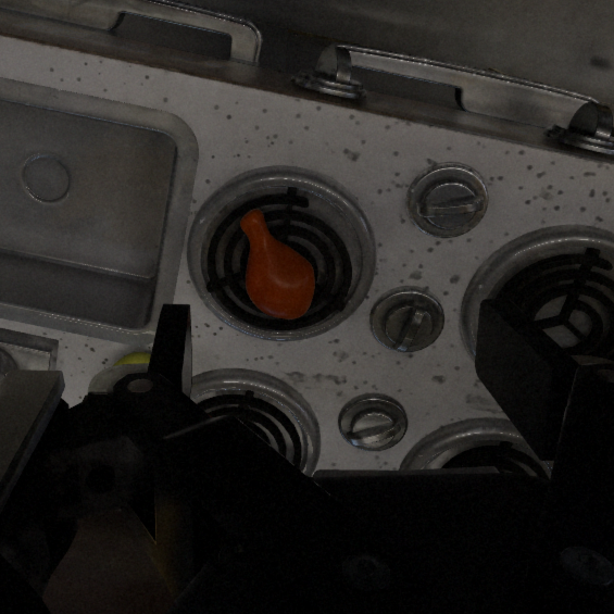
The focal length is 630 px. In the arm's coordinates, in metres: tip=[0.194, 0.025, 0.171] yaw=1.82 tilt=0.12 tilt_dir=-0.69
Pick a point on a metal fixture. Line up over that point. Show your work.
Metal fixture: pixel (335, 70)
Going straight down, the gripper lands at: (307, 113)
Error right in the image ≈ 0.020 m
Error up in the image ≈ 0.024 m
Image right, in the arm's axes = (cos(yaw), sin(yaw)) = (cos(1.82), sin(1.82)) = (-0.247, 0.969)
Image up, in the arm's axes = (-sin(yaw), cos(yaw)) = (-0.969, -0.247)
Move = error right × image right + error up × image up = 0.020 × (-0.247, 0.969) + 0.024 × (-0.969, -0.247) = (-0.028, 0.013) m
New position = tip + move = (0.194, 0.025) + (-0.028, 0.013) = (0.166, 0.038) m
Distance to move = √((-0.028)² + 0.013²) = 0.031 m
Lined up before the move (within 0.02 m)? 0.031 ≥ 0.02, so no
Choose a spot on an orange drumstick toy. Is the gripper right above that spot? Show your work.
Orange drumstick toy: pixel (271, 263)
Going straight down, the gripper lands at: (307, 113)
Error right in the image ≈ -0.021 m
Error up in the image ≈ -0.091 m
Image right, in the arm's axes = (cos(yaw), sin(yaw)) = (cos(1.82), sin(1.82)) = (-0.247, 0.969)
Image up, in the arm's axes = (-sin(yaw), cos(yaw)) = (-0.969, -0.247)
Move = error right × image right + error up × image up = -0.021 × (-0.247, 0.969) + (-0.091) × (-0.969, -0.247) = (0.093, 0.002) m
New position = tip + move = (0.194, 0.025) + (0.093, 0.002) = (0.287, 0.027) m
Distance to move = √(0.093² + 0.002²) = 0.093 m
Lined up (within 0.02 m)? 0.093 ≥ 0.02, so no
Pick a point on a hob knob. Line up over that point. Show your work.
Hob knob: pixel (408, 327)
Going straight down, the gripper lands at: (307, 113)
Error right in the image ≈ 0.075 m
Error up in the image ≈ -0.147 m
Image right, in the arm's axes = (cos(yaw), sin(yaw)) = (cos(1.82), sin(1.82)) = (-0.247, 0.969)
Image up, in the arm's axes = (-sin(yaw), cos(yaw)) = (-0.969, -0.247)
Move = error right × image right + error up × image up = 0.075 × (-0.247, 0.969) + (-0.147) × (-0.969, -0.247) = (0.124, 0.109) m
New position = tip + move = (0.194, 0.025) + (0.124, 0.109) = (0.318, 0.134) m
Distance to move = √(0.124² + 0.109²) = 0.165 m
Lined up before the move (within 0.02 m)? 0.165 ≥ 0.02, so no
